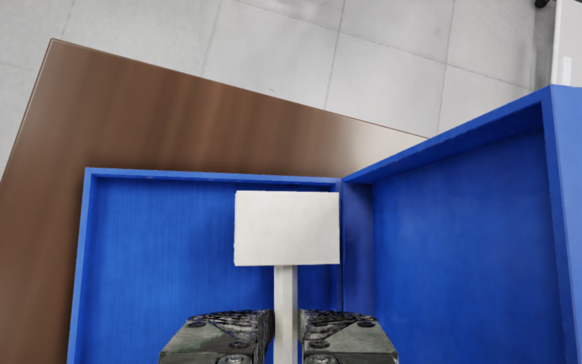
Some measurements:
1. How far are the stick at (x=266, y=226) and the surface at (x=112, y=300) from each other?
~8.5 centimeters
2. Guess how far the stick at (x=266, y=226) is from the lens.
~16.1 centimeters
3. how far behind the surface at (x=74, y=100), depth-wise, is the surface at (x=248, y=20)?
~99.5 centimeters
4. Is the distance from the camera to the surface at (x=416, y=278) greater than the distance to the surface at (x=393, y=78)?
No
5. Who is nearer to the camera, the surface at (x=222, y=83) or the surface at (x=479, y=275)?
The surface at (x=479, y=275)
